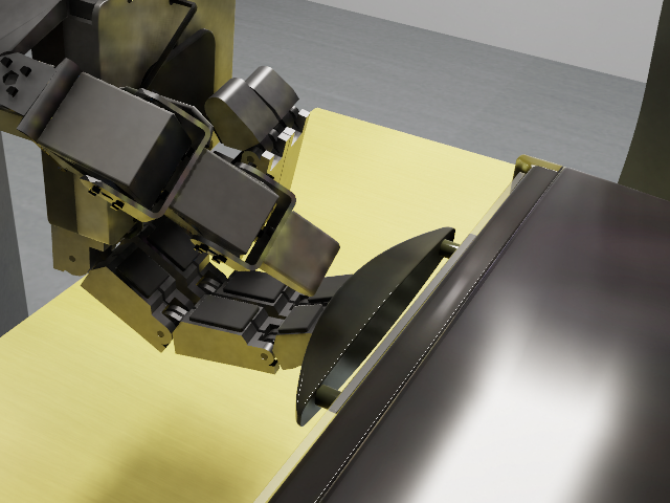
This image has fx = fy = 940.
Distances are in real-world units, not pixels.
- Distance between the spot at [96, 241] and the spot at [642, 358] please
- The distance from the spot at [96, 241] to the spot at [642, 358] is 25.1 cm.
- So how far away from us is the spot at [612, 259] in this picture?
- In camera coordinates, the spot at [612, 259] has a depth of 43.1 cm.
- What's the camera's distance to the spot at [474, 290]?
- The spot at [474, 290] lies at roughly 40.4 cm from the camera.
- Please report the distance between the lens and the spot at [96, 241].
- Relative to the camera, the spot at [96, 241] sits at a depth of 44.6 cm.
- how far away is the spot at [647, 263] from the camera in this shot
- Seen from the camera, the spot at [647, 263] lies at a depth of 43.1 cm.
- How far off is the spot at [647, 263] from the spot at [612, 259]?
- Straight-line distance, the spot at [612, 259] to the spot at [647, 263]: 1.6 cm.
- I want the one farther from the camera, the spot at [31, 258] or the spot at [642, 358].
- Of the spot at [31, 258] and the spot at [642, 358], the camera is farther from the spot at [31, 258].
